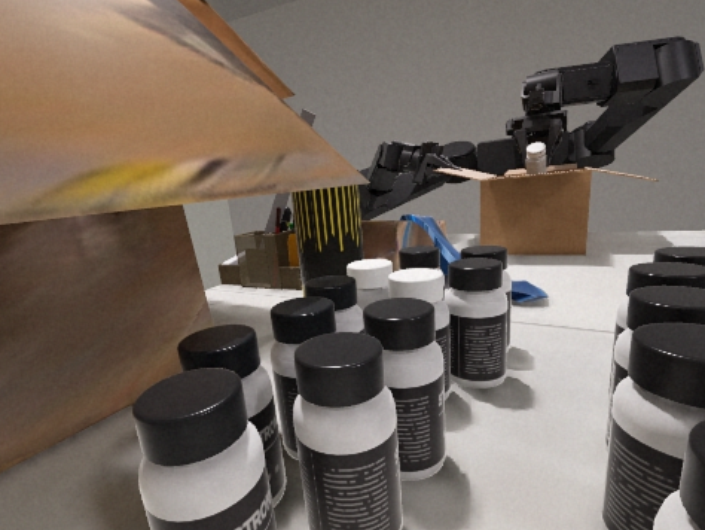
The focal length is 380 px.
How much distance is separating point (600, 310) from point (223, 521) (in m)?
0.475

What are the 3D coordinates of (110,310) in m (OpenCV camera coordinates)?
(-0.203, 0.039, 0.307)

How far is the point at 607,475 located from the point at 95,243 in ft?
1.183

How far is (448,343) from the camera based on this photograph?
295 mm

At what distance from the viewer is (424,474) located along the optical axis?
0.219 metres

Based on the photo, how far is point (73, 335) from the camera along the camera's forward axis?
0.928 ft

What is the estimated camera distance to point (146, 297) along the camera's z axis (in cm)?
33.3

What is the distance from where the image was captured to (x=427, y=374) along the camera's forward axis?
20.8 centimetres

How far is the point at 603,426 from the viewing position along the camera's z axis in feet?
0.854

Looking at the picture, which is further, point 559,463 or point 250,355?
point 559,463

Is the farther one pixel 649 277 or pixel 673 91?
pixel 673 91

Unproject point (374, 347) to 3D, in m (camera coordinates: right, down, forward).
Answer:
(0.009, 0.037, 0.170)

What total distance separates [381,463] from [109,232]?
27.8 centimetres

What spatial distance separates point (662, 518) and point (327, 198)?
17.88 inches

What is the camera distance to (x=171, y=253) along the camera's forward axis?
35.3cm

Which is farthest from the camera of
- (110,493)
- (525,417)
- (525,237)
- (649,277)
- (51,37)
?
(525,237)

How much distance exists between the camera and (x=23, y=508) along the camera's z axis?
0.214 m
